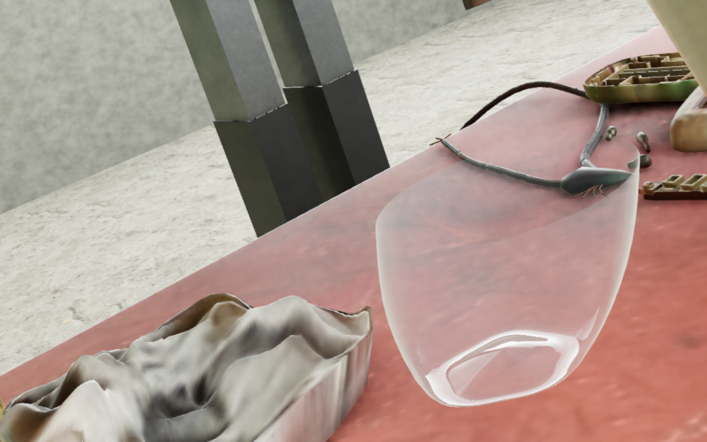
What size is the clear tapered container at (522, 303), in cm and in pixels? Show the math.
Real span ≈ 8.3 cm
Edges: (381, 297), (631, 247)
Span in the image = √((631 − 381)² + (297 − 247)²) = 255 px
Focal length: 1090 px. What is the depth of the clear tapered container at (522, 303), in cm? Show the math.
Distance = focal length × real span / span in the image = 1090 × 8.3 / 255 = 35.5 cm
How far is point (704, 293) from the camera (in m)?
0.398
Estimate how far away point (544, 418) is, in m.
0.356
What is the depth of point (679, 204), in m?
0.480
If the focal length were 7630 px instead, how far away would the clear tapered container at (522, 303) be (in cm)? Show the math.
Distance = focal length × real span / span in the image = 7630 × 8.3 / 255 = 248.3 cm
